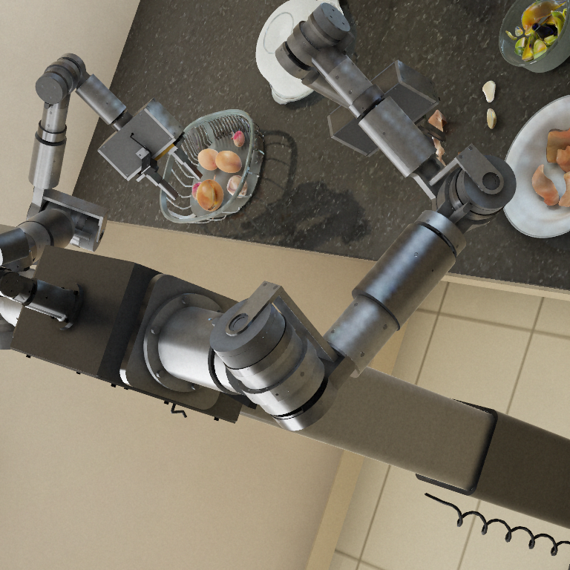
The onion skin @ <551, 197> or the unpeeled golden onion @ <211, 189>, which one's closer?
the onion skin
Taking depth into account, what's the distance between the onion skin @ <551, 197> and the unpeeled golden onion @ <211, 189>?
0.83 metres
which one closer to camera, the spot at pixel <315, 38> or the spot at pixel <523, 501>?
the spot at pixel <315, 38>
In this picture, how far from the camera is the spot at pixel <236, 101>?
2.82 metres
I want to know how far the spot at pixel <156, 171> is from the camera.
2.64 metres
